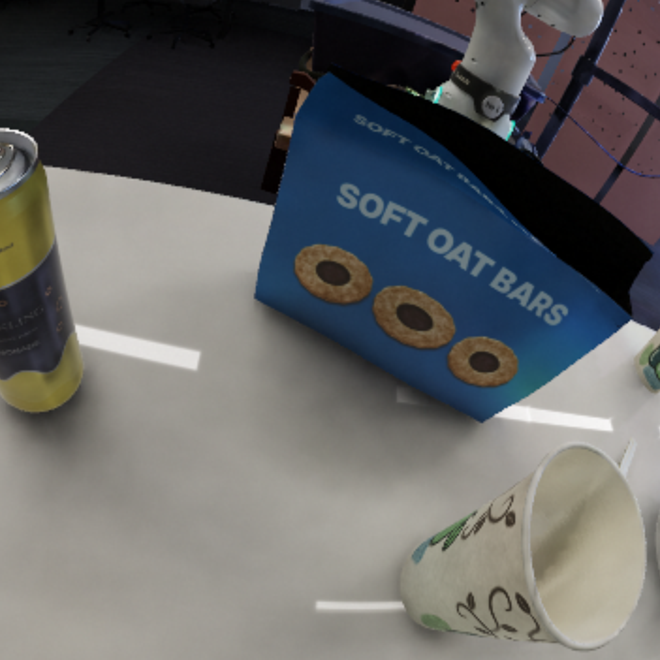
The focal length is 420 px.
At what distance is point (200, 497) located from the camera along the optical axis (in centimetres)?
20.1

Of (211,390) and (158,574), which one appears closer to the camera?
(158,574)

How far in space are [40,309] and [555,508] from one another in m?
0.262

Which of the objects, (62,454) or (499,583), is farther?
(62,454)

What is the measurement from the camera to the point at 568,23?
1.512ft

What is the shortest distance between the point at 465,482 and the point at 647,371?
13.65 inches

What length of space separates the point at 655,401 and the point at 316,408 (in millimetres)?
459

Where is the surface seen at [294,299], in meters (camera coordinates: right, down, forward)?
(-0.024, -0.020, 0.279)

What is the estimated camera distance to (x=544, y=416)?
12.95 inches

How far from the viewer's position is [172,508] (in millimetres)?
192

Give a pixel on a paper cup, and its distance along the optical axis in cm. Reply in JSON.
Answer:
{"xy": [589, 550], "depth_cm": 16.7}

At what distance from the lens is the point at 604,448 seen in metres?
0.336

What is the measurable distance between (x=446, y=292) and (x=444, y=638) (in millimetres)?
200

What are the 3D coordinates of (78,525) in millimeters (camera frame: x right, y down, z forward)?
(-121, 102, 167)

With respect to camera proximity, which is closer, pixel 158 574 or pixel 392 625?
pixel 158 574

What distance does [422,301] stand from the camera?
0.238m

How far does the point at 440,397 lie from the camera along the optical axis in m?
0.294

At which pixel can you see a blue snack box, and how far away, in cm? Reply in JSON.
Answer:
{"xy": [504, 243], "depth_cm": 18.6}

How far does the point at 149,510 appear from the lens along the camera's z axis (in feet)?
0.613
